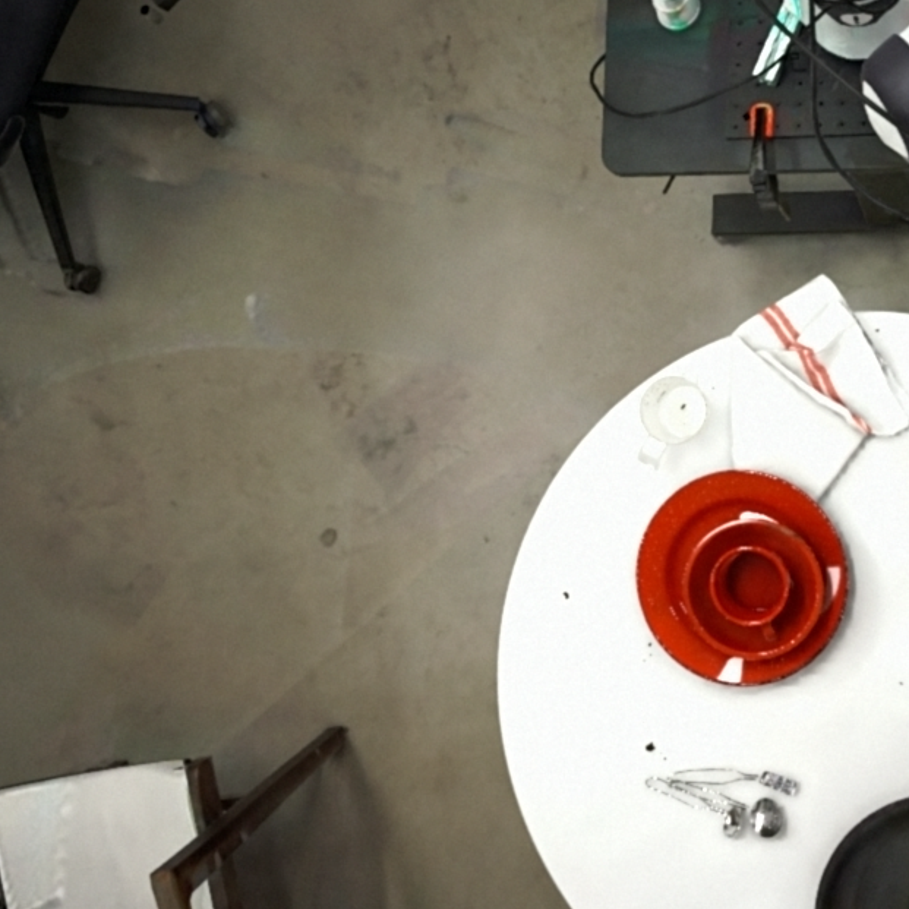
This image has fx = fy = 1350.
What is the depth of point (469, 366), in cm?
256.4
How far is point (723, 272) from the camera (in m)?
2.454
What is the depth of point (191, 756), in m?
2.659
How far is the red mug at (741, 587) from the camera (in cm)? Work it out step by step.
Actual size ≈ 9.2 cm
Edge pixels: (710, 580), (787, 599)
Apparent size = √((787 − 710)² + (599 − 580)²) = 79 px
Distance = focal length × actual size ÷ apparent size = 1350 × 9.2 ÷ 79 = 157.2 cm
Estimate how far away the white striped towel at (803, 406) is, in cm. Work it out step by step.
Actual size ≈ 21.6 cm
Edge pixels: (746, 320), (844, 466)
Apparent size = √((844 − 746)² + (466 − 320)²) = 176 px
Distance = focal length × actual size ÷ apparent size = 1350 × 21.6 ÷ 176 = 165.7 cm
